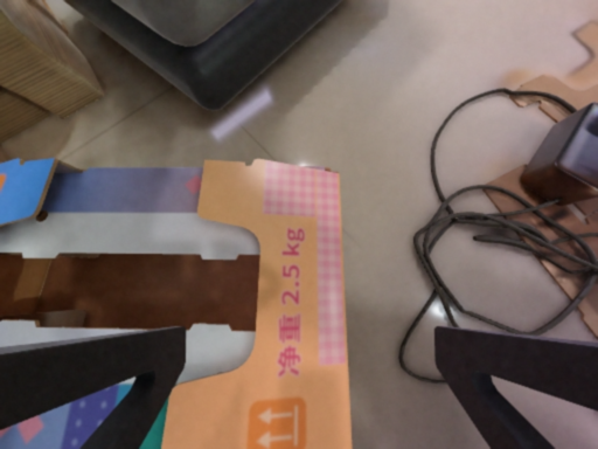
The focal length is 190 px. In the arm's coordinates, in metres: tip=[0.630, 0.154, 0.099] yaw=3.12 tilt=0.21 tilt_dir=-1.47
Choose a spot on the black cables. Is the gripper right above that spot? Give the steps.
Black cables: at (591, 282)
Going straight down, the gripper lands at: (306, 302)
Error right in the image ~ 0.358 m
Error up in the image ~ 0.011 m
Image right, in the arm's axes = (cos(yaw), sin(yaw)) = (cos(3.12), sin(3.12)) = (-1.000, 0.022)
Image up, in the arm's axes = (-sin(yaw), cos(yaw)) = (-0.022, -1.000)
Move = error right * image right + error up * image up = 0.358 * (-1.000, 0.022) + 0.011 * (-0.022, -1.000) = (-0.358, -0.003) m
Target = tip + move = (0.630, 0.154) + (-0.358, -0.003) = (0.272, 0.151) m
Length of the move = sqrt((-0.358)**2 + (-0.003)**2) = 0.358 m
Lined up (within 0.02 m)? 0.358 >= 0.02, so no
